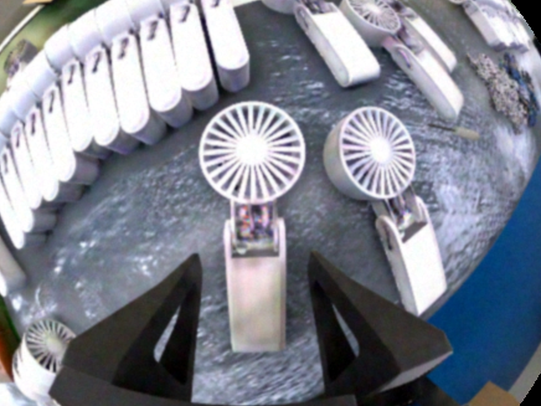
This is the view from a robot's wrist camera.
* **the surface at [439, 217] lateral side relative to the gripper:** right
* **end effector approach offset of the small screwdriver (inches):** 3.8
* **pre-approach end effector alignment for the small screwdriver (inches; use signs: + is right and up):** +9.5, +2.6
* **the surface at [125, 219] offset from the jaw tips along pointing direction (inches):** 2.3
* **the surface at [135, 203] lateral offset from the fingertips (inches; use signs: + is right):** -3.8
